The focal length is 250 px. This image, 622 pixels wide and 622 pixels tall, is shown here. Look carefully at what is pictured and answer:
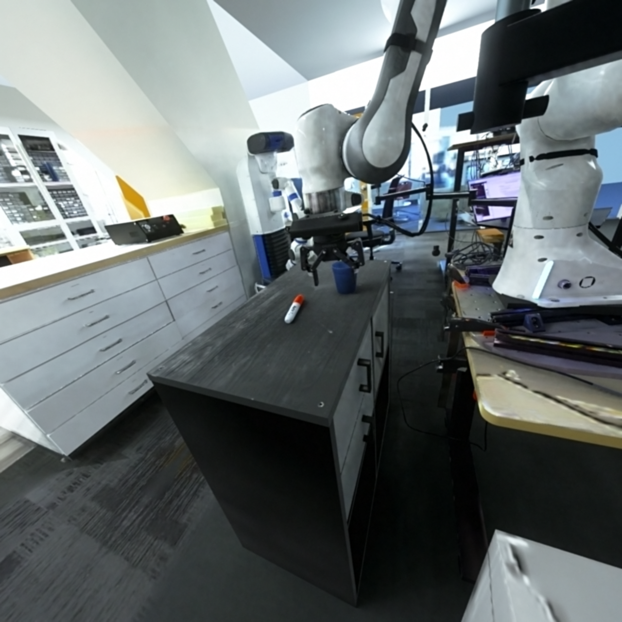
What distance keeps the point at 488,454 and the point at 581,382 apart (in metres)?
0.843

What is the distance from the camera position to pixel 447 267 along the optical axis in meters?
0.753

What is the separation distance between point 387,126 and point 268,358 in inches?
17.00

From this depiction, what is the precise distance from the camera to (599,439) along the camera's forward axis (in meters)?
0.305

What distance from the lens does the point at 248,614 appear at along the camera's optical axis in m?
0.699

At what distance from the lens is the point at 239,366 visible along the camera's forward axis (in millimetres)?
480

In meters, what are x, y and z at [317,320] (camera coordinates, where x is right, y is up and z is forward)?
(0.016, -0.023, 0.601)

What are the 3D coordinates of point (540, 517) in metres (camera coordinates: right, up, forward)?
(0.742, -0.670, 0.800)

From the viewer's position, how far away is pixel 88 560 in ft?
2.835

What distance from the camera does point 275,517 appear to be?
596mm

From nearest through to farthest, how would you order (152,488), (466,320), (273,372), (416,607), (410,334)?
(273,372) → (466,320) → (416,607) → (152,488) → (410,334)

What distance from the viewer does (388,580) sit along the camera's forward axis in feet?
2.368

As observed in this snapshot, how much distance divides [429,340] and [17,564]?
2.159m

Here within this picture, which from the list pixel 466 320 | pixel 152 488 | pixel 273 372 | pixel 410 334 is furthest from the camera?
pixel 410 334

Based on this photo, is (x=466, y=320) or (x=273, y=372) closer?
(x=273, y=372)

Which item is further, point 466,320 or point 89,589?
point 89,589

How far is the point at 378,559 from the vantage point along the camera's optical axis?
0.765 meters

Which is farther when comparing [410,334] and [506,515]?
[410,334]

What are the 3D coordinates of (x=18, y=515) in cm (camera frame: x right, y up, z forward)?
(-122.6, -85.6, 103.4)

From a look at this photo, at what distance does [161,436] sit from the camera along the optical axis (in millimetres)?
1296

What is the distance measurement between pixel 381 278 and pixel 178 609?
116.2 centimetres

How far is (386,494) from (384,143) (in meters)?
1.095

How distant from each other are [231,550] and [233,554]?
0.013 metres
